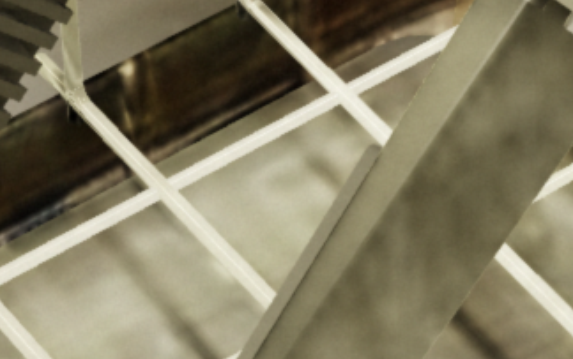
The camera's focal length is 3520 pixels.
Question: Of the two, point (506, 144) and point (22, 282), which one is farther back?
Answer: Point (22, 282)

Question: depth of point (188, 112)
Answer: ~32.8 inches

Question: I'd like the distance from the camera to point (264, 232).
Answer: ~32.2 inches

Question: 16 inches — is point (349, 89) closer than that to the camera? (yes/no)
Answer: No

Question: Which of the two, point (266, 38) or point (379, 349), is further from the camera?
Answer: Point (266, 38)

Question: Based on this photo, what's the distance between point (188, 112) and point (22, 282)?
Answer: ~2.4 inches

